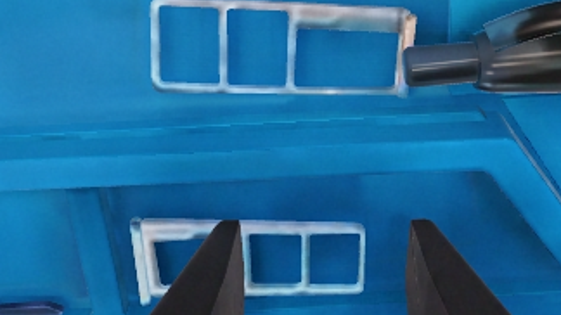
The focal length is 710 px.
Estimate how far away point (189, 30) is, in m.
0.104
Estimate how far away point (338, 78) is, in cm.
10.7
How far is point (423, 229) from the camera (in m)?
0.101
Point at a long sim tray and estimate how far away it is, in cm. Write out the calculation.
Location: (328, 11)
Edges: (282, 93), (284, 1)
Size in the image = sqrt((284 - 282)^2 + (93 - 1)^2) = 92 px
True size ≈ 1.4 cm
Distance = focal length * true size / size in the image = 710 * 1.4 / 92 = 10.8 cm
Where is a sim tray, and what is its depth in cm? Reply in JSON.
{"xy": [305, 234], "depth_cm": 11.6}
